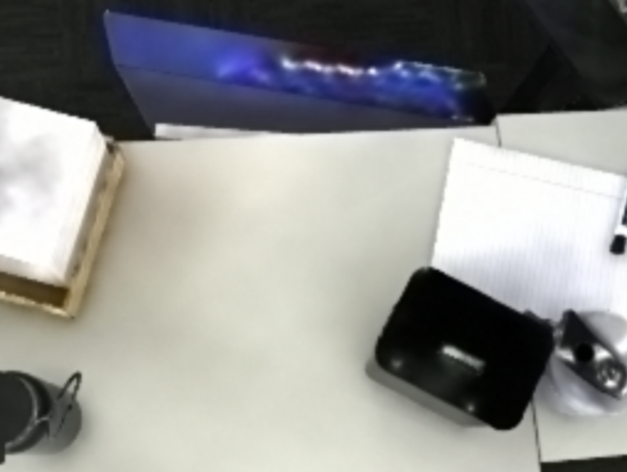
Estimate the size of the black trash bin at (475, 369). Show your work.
Actual span ≈ 17.7 cm
Opposite edges: (387, 316), (535, 391)
Span in pixels = √((535 − 387)² + (391 − 316)²) = 166 px
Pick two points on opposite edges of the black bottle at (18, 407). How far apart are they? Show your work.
Actual span ≈ 8.2 cm
Opposite edges: (18, 370), (18, 454)
Span in pixels = 454 − 370 = 84 px
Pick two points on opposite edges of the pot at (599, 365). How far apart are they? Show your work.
Actual span ≈ 12.9 cm
Opposite edges: (580, 309), (616, 414)
Span in pixels = √((616 − 580)² + (414 − 309)²) = 111 px
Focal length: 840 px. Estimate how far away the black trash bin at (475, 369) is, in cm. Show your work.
Distance from the camera = focal length × actual span / span in pixels = 840 × 17.7 / 166 = 89.6 cm
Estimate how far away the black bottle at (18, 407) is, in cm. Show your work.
Distance from the camera = focal length × actual span / span in pixels = 840 × 8.2 / 84 = 82.0 cm
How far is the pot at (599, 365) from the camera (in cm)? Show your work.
Distance from the camera = focal length × actual span / span in pixels = 840 × 12.9 / 111 = 97.6 cm
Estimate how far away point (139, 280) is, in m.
1.050
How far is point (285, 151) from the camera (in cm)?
110.1
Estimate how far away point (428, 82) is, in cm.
118.0
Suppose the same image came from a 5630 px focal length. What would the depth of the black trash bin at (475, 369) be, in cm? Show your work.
Distance from the camera = focal length × actual span / span in pixels = 5630 × 17.7 / 166 = 600.3 cm
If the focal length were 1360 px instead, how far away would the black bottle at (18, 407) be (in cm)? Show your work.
Distance from the camera = focal length × actual span / span in pixels = 1360 × 8.2 / 84 = 132.8 cm
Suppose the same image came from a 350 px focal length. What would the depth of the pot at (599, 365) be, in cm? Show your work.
Distance from the camera = focal length × actual span / span in pixels = 350 × 12.9 / 111 = 40.7 cm
